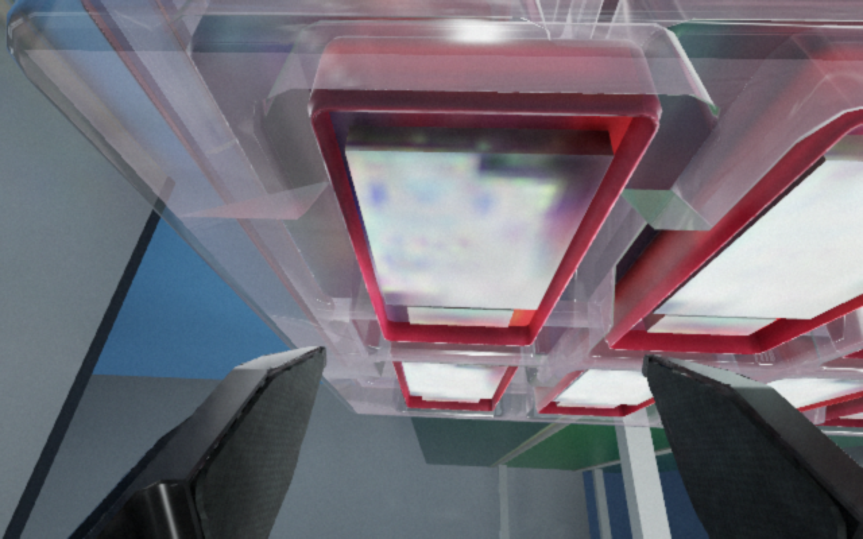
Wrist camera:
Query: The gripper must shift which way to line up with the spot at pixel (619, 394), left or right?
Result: right
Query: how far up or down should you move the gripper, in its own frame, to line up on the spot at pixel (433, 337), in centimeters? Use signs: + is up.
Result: -2.7
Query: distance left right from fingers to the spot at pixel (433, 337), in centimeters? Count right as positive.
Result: -1.4
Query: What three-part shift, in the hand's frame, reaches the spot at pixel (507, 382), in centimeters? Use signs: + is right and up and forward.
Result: (2.2, -7.3, 9.1)
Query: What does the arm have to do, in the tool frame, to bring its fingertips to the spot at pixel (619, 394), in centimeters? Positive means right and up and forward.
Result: (8.5, -8.9, 10.5)
